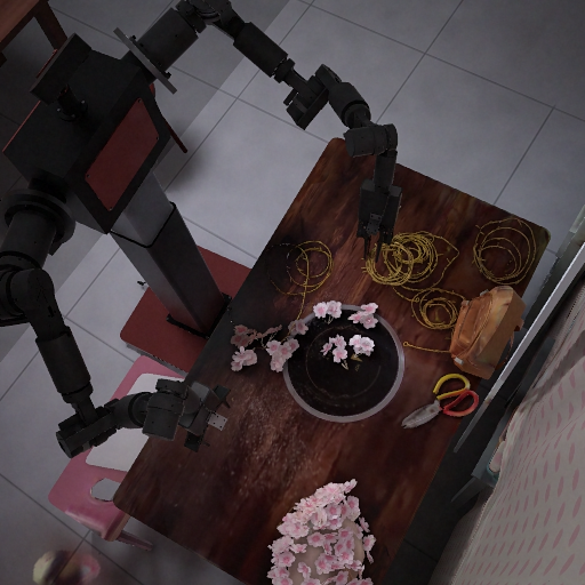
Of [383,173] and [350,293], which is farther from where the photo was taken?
[350,293]

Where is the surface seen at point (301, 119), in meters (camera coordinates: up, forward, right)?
(0.436, 1.756, 0.022)

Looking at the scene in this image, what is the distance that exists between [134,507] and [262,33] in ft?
3.98

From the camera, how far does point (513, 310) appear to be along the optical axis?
161.2cm

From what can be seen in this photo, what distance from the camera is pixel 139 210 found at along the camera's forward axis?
1829mm

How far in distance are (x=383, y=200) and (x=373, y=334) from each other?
376 mm

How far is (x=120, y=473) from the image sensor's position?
212.9 centimetres

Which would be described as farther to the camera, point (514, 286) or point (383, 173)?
point (514, 286)

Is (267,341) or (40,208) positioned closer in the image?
(40,208)

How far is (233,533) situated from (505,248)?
1.01 m

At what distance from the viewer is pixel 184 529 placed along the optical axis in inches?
66.59

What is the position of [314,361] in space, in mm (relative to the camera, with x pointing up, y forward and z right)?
(-180, 1816, 58)

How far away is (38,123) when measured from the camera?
1528 mm

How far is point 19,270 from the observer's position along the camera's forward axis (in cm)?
142.8

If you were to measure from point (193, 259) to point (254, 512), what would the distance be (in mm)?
871

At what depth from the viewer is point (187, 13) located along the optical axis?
1.62 m

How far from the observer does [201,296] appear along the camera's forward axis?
242.3 centimetres
